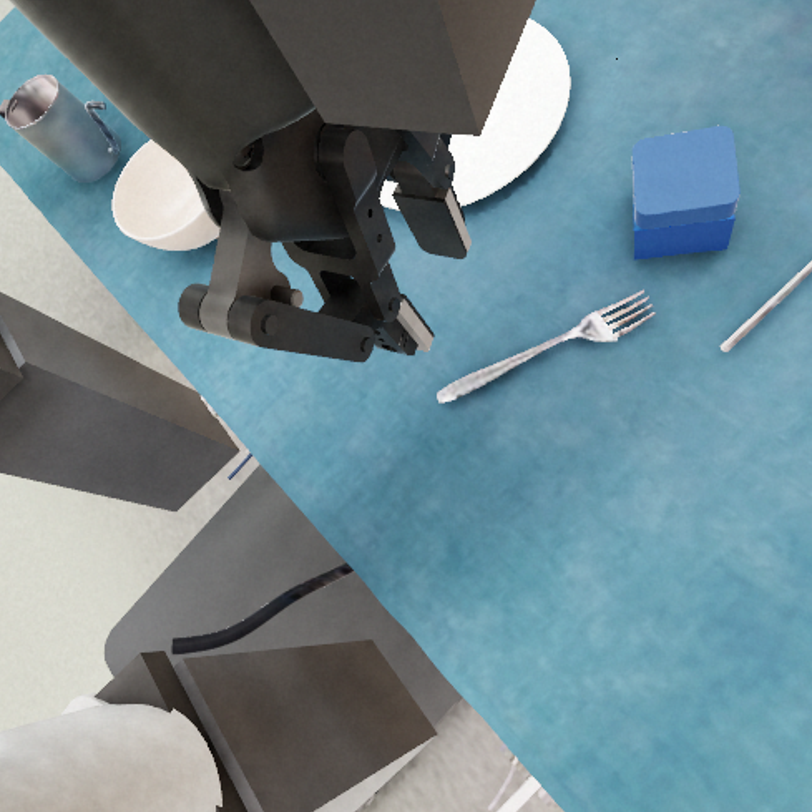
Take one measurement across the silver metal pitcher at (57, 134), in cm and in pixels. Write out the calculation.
True span ≈ 6.6 cm
Edges: (42, 152), (83, 103)
Apparent span = √((83 - 42)² + (152 - 103)²) = 64 px
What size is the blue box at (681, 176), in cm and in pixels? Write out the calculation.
True span ≈ 7.8 cm
Edges: (676, 132), (690, 252)
Apparent span = √((690 - 676)² + (252 - 132)²) = 121 px
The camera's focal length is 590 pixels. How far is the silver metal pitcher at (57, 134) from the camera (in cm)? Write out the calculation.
Depth = focal length × true span / apparent span = 590 × 6.6 / 64 = 60.8 cm
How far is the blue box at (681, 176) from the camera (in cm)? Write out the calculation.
Depth = focal length × true span / apparent span = 590 × 7.8 / 121 = 38.0 cm
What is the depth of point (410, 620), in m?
0.404
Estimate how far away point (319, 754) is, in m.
0.496
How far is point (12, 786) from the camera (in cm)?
30.2
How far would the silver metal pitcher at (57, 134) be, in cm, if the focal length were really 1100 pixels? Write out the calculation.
Depth = focal length × true span / apparent span = 1100 × 6.6 / 64 = 113.4 cm
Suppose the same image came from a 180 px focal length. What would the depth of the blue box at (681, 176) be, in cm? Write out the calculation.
Depth = focal length × true span / apparent span = 180 × 7.8 / 121 = 11.6 cm
